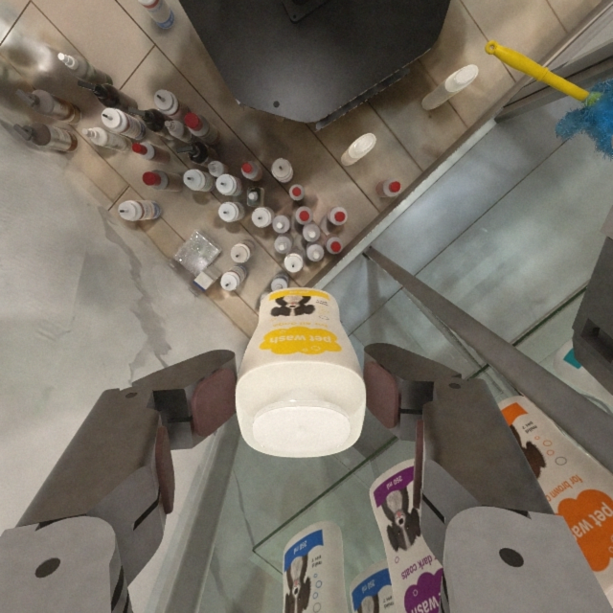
farther from camera: the pump bottle @ (70, 110) or the duster @ (590, 114)? Reply in plain English.
=> The pump bottle, I'd say.
Which is further off, the spot at (251, 163) or the spot at (341, 20)? Reply in plain English.
=> the spot at (251, 163)
Compute the depth of the blue label bottle @ (310, 557) in camera coordinates. Reply in plain English.
=> Close to 14.2 in.
What's the distance to the yellow label bottle @ (283, 374) from the camera position? Reply in plain English.
=> Depth: 7.1 in.
Estimate the distance from the camera to the spot at (257, 142). Reply in plain English.
=> Roughly 39.6 in from the viewpoint.
Find the depth of the spot at (326, 57). Reply in plain English.
=> 28.5 in from the camera.
Find the distance between the blue label bottle @ (310, 557) and the spot at (326, 57). Reply in plain English.
=> My estimate is 33.1 in.
nearer the camera? the spot at (147, 608) or the spot at (140, 9)
Reply in plain English.
=> The spot at (147, 608) sits closer.
